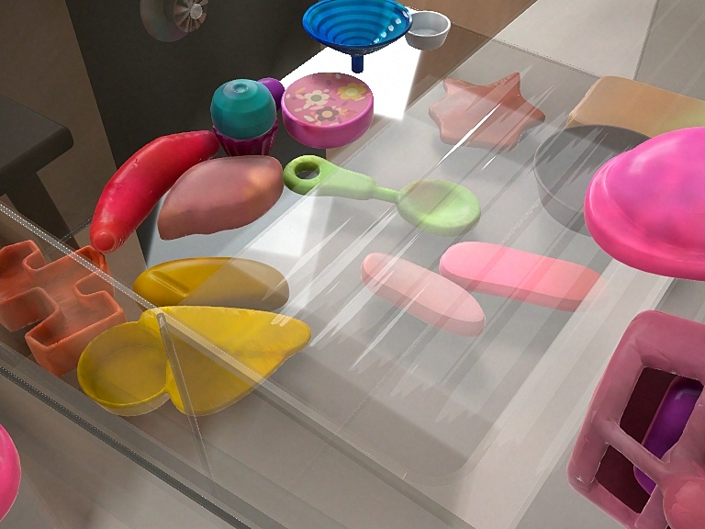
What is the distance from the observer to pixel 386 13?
42.6cm

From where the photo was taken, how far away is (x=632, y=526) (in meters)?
0.119

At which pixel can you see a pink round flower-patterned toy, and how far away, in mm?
(319, 104), 392 mm

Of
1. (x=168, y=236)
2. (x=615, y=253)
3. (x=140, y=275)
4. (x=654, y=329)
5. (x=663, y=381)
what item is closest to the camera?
(x=654, y=329)

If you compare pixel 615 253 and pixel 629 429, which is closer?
pixel 629 429

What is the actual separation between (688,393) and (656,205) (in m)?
0.066

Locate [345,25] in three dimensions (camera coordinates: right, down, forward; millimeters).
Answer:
(-4, -132, 430)

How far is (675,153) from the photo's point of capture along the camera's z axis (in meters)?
0.175

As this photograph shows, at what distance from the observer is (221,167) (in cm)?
35.9

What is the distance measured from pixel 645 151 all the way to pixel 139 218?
229mm

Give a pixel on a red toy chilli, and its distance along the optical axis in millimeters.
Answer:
[162,162], 354 millimeters

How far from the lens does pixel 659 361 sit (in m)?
0.115

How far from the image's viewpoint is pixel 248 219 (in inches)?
13.85

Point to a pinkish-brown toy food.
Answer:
[192,207]

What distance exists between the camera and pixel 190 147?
0.365 metres

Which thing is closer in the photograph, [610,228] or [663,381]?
[663,381]

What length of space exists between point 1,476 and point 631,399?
0.371 feet

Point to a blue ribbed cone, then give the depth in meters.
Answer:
[378,28], 0.427 meters

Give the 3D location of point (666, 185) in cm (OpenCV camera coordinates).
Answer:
(6.9, -1.7, 17.2)

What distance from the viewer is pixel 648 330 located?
11.9cm

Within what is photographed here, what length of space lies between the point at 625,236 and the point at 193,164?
24.0cm

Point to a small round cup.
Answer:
(427, 22)
